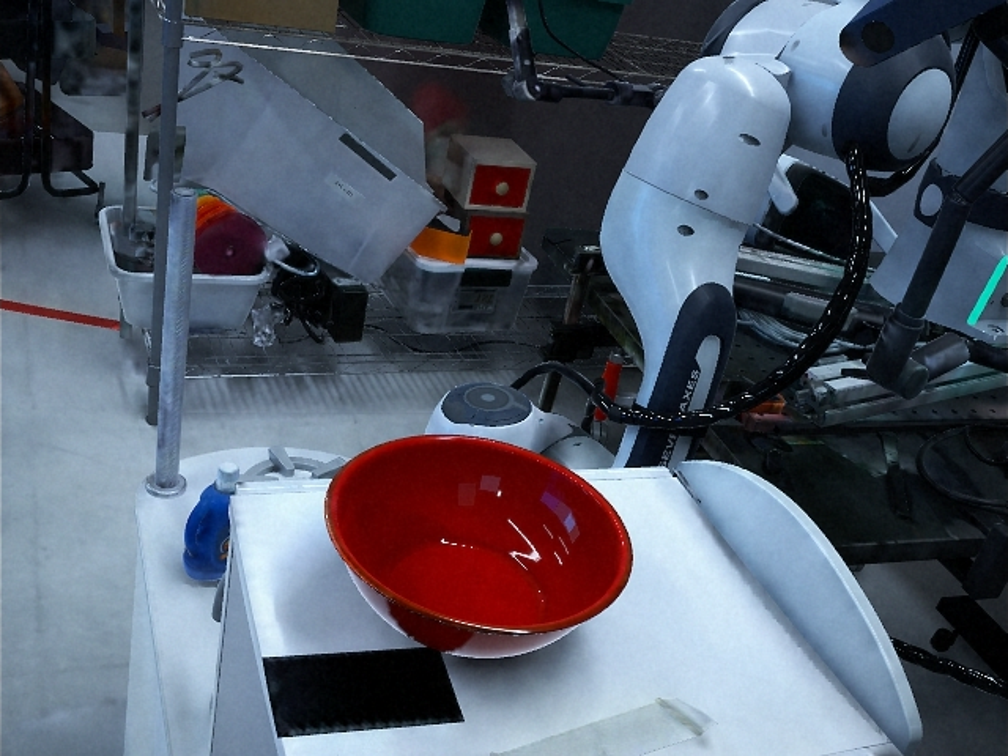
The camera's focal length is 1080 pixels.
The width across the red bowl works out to 15.4cm.
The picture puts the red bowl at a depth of 61.5cm.
